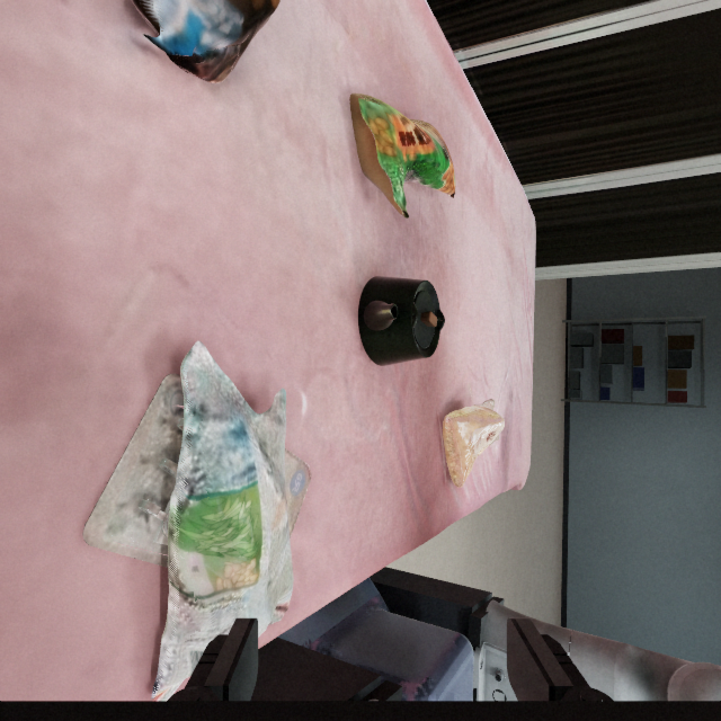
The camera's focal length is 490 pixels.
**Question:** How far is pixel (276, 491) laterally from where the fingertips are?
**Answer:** Left by 6.2 cm

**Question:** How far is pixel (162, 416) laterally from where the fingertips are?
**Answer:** Left by 12.4 cm

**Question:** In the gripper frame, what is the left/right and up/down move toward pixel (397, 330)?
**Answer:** Right by 2.8 cm, then up by 12.5 cm

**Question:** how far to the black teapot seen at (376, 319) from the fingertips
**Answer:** 32.3 cm

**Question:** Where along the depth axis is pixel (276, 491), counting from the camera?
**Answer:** 31.8 cm

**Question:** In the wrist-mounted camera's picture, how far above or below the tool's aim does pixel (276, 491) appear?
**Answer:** Up by 1.1 cm

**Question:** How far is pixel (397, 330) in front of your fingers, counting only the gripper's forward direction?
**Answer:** 30.4 cm

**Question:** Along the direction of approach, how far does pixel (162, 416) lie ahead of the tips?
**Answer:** 11.5 cm

